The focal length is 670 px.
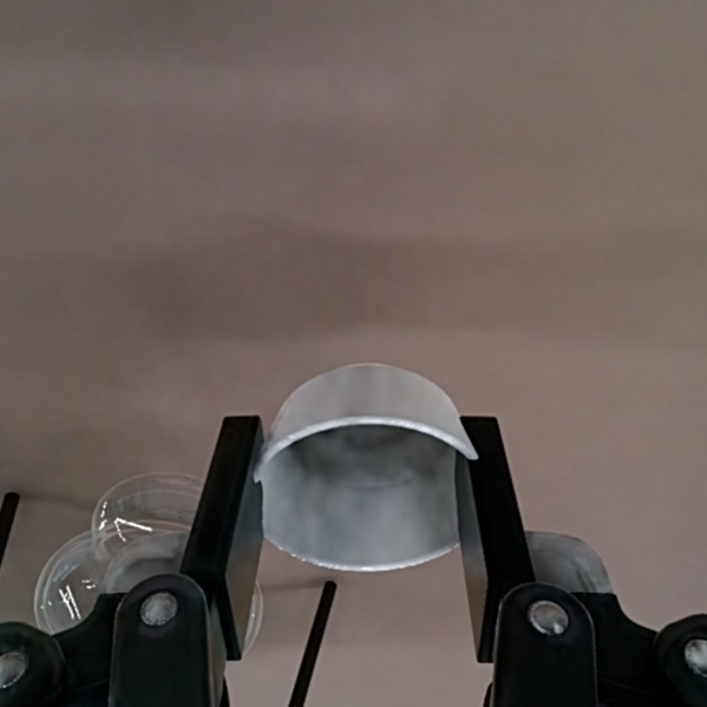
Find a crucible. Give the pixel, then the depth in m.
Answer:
[354,506], 0.145 m

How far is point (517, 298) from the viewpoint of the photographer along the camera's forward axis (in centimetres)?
19.8

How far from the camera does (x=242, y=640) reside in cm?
11.1

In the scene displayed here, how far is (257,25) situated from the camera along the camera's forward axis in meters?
0.16

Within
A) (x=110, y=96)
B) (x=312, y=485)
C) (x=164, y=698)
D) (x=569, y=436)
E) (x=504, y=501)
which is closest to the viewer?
(x=164, y=698)

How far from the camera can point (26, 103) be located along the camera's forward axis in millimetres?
168

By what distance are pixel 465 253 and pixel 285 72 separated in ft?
0.22

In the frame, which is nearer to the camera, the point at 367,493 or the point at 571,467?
the point at 367,493

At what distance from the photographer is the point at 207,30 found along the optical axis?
157 millimetres

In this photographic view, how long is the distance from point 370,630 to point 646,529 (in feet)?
0.42

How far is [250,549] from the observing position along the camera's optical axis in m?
0.12

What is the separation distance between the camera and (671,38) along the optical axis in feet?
0.51

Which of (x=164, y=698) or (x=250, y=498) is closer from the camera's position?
(x=164, y=698)

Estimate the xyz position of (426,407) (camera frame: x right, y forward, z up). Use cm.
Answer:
(1.3, 11.8, -1.0)

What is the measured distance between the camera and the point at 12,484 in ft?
0.83

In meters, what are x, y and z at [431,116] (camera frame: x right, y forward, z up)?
(0.020, 0.167, 0.059)

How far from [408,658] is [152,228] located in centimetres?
23.6

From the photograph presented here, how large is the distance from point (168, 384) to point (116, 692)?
0.480ft
